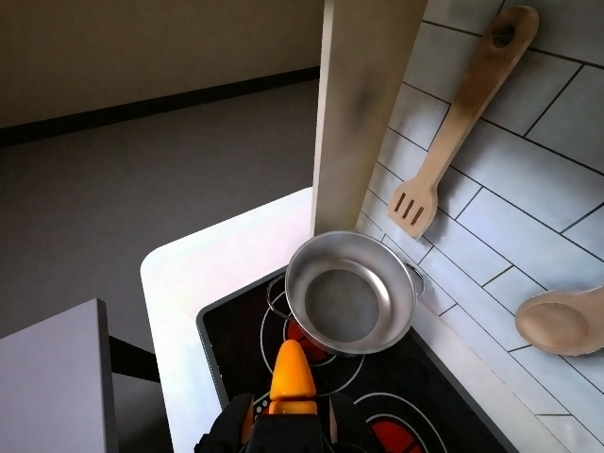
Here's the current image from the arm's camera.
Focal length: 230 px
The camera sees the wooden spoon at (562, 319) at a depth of 5.4 in.
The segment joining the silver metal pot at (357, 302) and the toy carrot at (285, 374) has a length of 4.3 in.
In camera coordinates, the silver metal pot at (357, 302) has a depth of 10.1 in.
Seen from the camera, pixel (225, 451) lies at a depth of 4.4 in.
